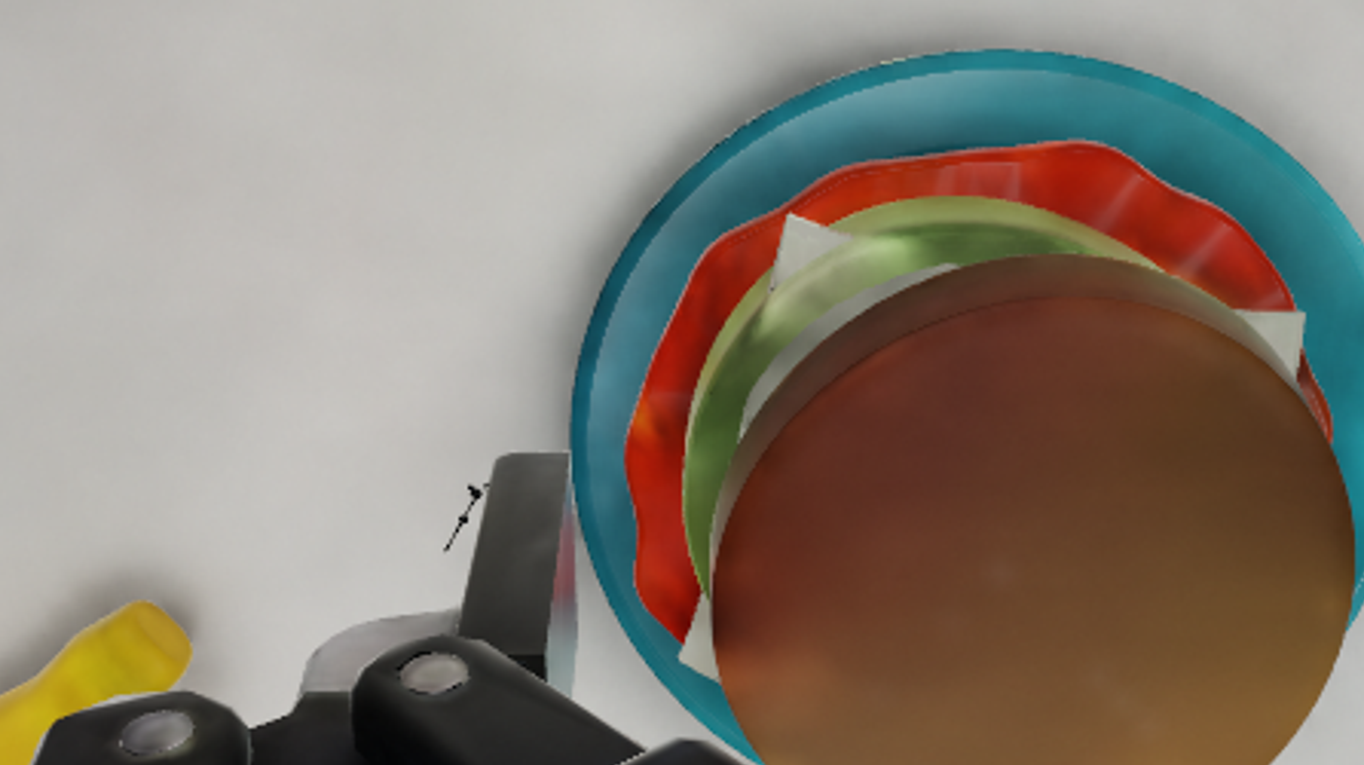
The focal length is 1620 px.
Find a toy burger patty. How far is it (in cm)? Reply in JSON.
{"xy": [1059, 634], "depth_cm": 17.0}
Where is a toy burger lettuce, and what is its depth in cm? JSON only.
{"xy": [726, 374], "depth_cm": 17.3}
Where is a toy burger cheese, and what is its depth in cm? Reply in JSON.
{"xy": [824, 328], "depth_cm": 16.9}
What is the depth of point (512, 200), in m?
0.202
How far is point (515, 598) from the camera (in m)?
0.131
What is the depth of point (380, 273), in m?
0.205
